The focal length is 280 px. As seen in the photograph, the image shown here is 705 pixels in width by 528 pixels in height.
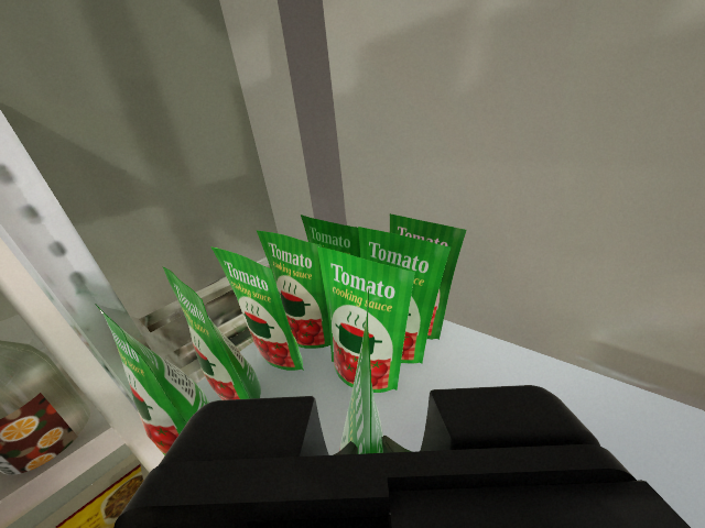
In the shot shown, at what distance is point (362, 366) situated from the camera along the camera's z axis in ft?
0.410

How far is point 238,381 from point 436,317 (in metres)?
0.249

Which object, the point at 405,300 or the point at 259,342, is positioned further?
the point at 259,342

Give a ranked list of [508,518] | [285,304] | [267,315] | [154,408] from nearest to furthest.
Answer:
1. [508,518]
2. [154,408]
3. [267,315]
4. [285,304]

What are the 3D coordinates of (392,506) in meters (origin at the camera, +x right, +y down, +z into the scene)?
(0.004, 0.026, 0.030)

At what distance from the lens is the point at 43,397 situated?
0.262m

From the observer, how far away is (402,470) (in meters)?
0.032

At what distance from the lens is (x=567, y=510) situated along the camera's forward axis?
29mm

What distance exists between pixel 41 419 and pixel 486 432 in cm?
40.3

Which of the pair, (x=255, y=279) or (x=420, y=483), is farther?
(x=255, y=279)

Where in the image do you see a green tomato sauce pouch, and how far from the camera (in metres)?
(365,418), 0.107 metres

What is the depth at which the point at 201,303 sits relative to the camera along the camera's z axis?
230 mm

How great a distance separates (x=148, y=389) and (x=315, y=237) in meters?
0.253

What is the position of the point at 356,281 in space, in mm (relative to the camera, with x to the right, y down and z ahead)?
(4, 17, 272)

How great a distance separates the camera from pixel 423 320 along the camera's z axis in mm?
313

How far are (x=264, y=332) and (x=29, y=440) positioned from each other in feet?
0.735

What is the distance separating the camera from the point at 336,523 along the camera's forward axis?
3.4cm

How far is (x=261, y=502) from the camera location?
30 mm
